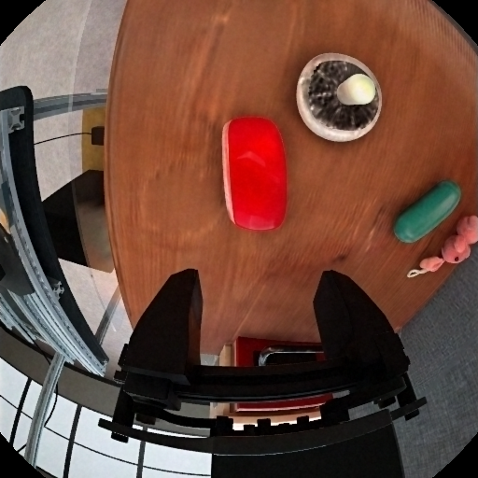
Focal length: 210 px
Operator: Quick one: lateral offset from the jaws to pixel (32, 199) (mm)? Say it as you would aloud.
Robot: left: two hundred fourteen millimetres
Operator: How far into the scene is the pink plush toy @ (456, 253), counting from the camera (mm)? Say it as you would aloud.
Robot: one hundred thirty millimetres
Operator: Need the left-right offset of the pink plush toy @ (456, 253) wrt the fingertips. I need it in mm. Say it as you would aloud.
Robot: right: two hundred seven millimetres
